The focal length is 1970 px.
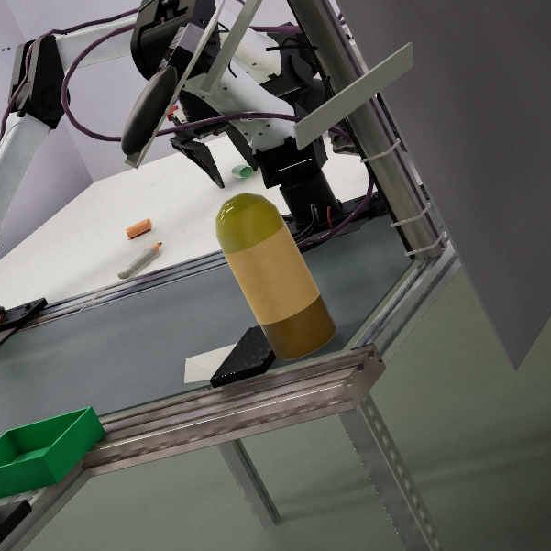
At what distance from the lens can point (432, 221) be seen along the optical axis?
2.235m

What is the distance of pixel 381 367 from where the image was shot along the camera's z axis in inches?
81.10

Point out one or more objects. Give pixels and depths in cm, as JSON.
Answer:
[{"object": "bottle", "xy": [283, 323], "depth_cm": 209.9}, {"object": "grey pen", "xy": [132, 269], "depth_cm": 284.8}, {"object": "black slab", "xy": [258, 356], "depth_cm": 215.2}, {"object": "green bin", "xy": [60, 446], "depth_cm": 214.0}]

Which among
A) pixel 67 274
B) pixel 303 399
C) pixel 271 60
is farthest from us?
pixel 67 274

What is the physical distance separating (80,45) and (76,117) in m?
0.699

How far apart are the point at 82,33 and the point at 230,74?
1.997 ft

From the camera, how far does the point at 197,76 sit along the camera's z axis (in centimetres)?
240.3

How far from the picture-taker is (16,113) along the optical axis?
294.5 centimetres

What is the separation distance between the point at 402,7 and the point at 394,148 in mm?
175

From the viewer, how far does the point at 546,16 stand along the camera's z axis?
2.615 meters

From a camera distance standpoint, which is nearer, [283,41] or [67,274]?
[283,41]

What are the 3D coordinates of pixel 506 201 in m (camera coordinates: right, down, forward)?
(0.277, -0.089, 2.359)

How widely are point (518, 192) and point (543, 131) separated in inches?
5.75

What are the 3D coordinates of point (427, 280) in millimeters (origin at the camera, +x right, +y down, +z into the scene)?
(170, 5, 2196)

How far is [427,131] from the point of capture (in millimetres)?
2235

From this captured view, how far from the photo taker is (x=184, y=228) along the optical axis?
297.8 centimetres

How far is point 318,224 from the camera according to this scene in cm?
256.5
